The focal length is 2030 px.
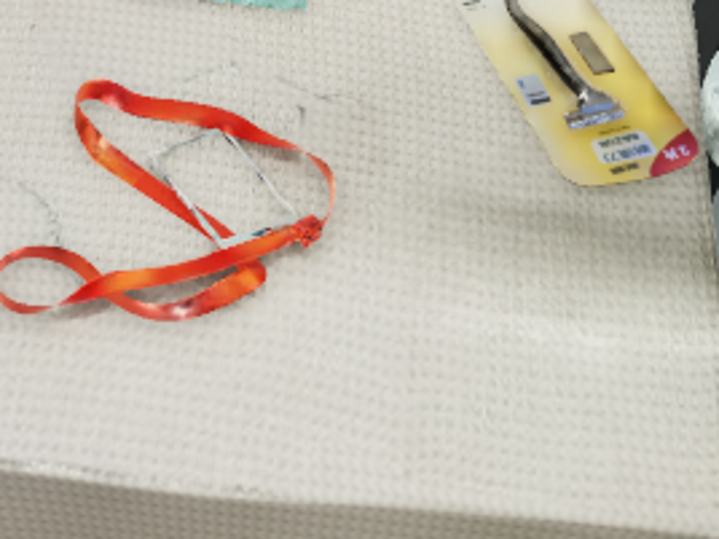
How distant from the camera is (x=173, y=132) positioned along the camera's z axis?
4.104 ft

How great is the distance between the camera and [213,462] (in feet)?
3.601

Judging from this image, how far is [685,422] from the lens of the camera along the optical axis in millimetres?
1159

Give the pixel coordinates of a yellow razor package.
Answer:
(618, 130)

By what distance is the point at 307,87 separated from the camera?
129.2 centimetres

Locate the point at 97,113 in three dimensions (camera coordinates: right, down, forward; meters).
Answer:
(-0.162, -0.097, 1.254)

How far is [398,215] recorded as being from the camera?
123.2 centimetres

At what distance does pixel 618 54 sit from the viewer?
1344 millimetres

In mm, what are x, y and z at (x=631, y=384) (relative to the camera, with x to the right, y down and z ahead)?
(155, 66, 1171)

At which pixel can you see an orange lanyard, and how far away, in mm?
(226,183), 1222 mm

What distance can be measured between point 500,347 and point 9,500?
11.57 inches

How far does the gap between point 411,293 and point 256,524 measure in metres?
0.173

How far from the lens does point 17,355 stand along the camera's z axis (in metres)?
1.126

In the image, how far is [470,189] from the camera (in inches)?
49.38
